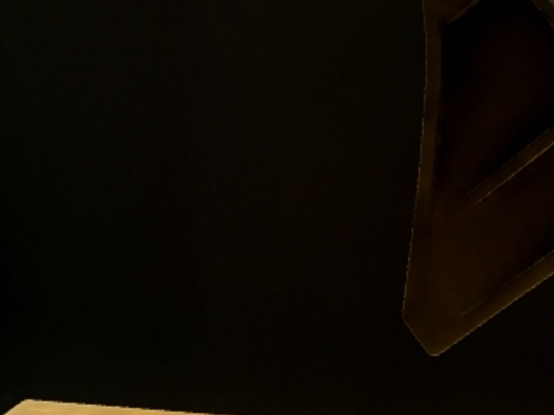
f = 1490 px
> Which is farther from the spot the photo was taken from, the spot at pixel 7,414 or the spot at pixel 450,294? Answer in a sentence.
The spot at pixel 7,414 is further away.
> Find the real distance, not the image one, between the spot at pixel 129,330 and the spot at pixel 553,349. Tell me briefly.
Straight line: 26.1cm.
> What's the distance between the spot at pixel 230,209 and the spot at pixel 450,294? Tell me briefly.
~57.2cm
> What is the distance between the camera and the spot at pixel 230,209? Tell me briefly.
Somewhere near 91.1cm.
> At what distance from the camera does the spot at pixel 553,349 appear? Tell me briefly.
Close to 91.8cm.
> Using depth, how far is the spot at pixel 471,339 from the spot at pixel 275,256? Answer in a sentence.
They're about 13.2cm apart.
